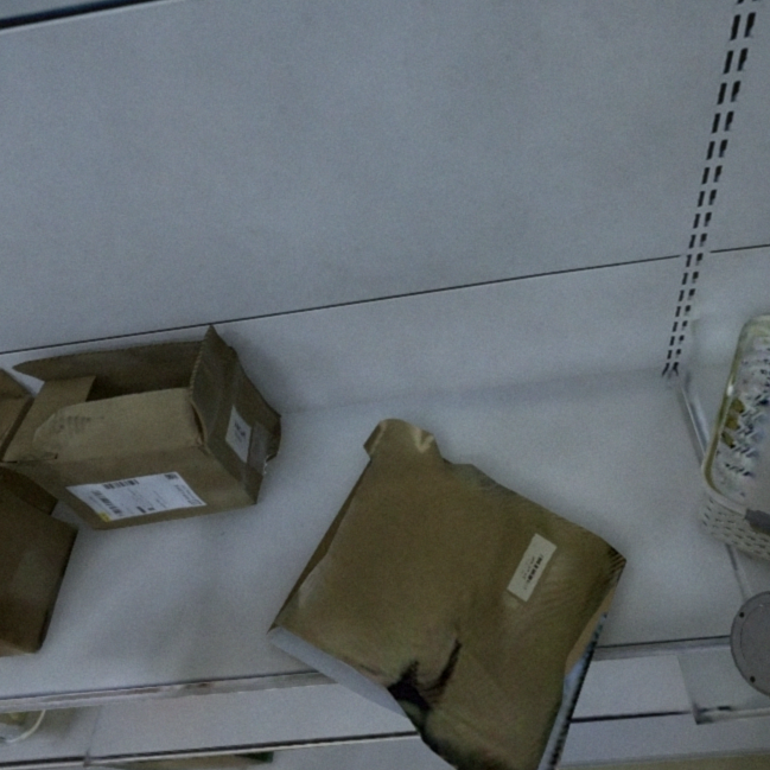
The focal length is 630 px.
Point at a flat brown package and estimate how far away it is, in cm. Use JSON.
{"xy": [443, 590], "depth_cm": 58.4}
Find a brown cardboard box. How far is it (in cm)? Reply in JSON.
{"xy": [152, 437], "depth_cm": 59.4}
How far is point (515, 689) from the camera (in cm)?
52.9
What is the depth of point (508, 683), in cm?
53.2
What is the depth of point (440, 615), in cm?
56.9
